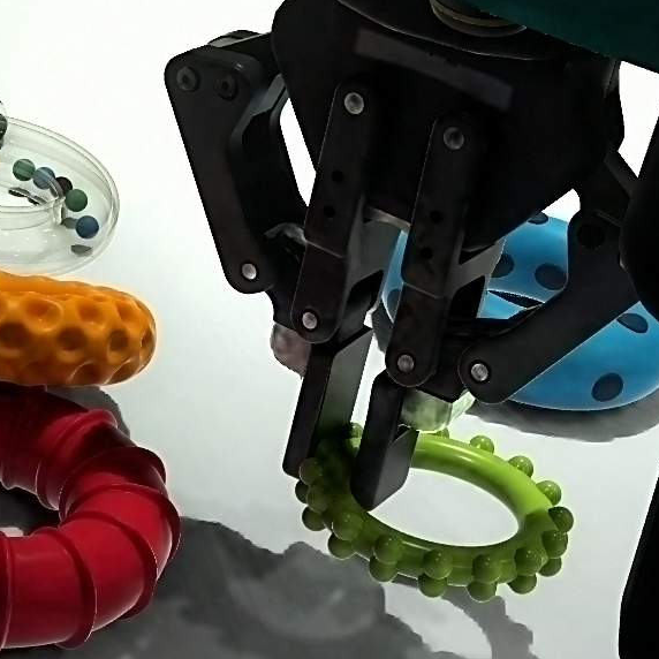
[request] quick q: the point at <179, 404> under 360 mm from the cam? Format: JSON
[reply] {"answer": false}
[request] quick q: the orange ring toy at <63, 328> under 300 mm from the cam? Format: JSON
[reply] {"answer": false}
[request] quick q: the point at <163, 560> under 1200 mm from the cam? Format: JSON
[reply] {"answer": true}
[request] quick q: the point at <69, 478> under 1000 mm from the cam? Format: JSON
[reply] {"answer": true}
